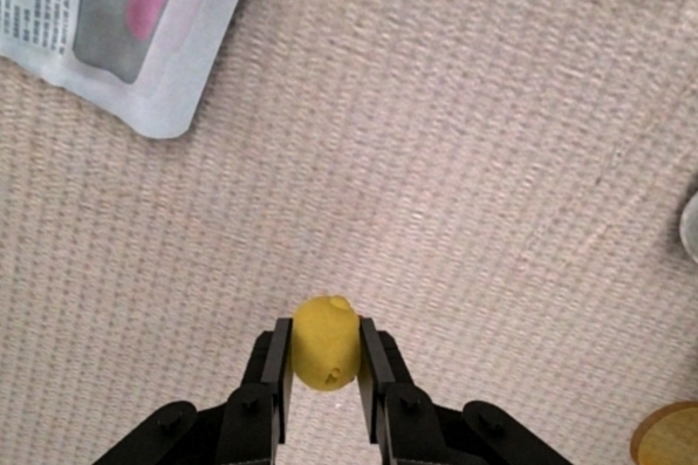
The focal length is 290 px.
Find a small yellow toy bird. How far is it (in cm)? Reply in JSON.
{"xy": [322, 342], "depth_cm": 10.2}
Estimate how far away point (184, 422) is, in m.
0.070
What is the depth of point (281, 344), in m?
0.100
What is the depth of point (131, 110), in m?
0.148
